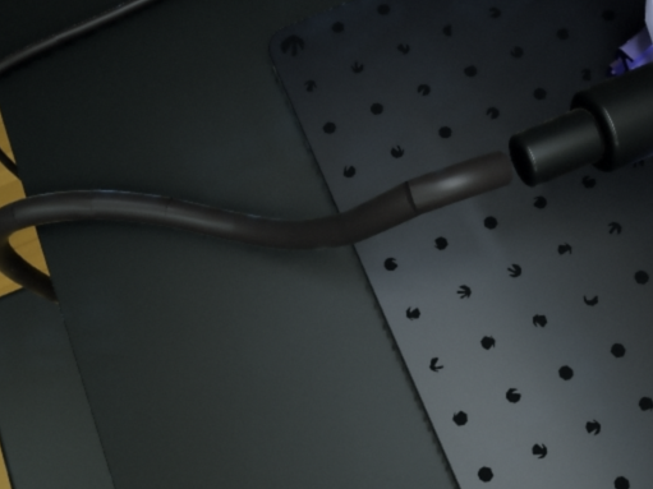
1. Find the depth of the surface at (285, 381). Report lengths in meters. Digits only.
0.350
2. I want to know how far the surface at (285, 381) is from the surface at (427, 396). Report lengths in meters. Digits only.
0.067
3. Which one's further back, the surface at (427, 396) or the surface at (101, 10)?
surface at (101, 10)
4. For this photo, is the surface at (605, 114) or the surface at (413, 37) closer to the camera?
surface at (605, 114)
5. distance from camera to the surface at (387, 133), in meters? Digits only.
0.369
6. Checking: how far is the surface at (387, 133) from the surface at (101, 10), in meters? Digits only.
0.178
